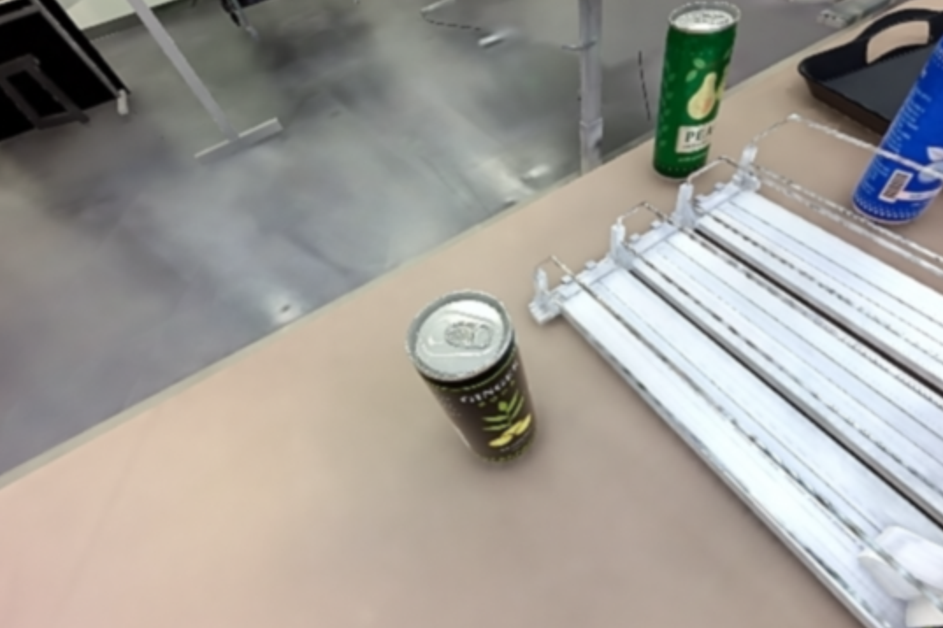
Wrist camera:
A gripper closing on the black soda can at (485, 363) needs an opening of about 4.8 cm.
From where the picture was taken, the black soda can at (485, 363) is about 19.6 cm away.
Side to side, the width of the green soda can at (691, 67) is about 5.2 cm.
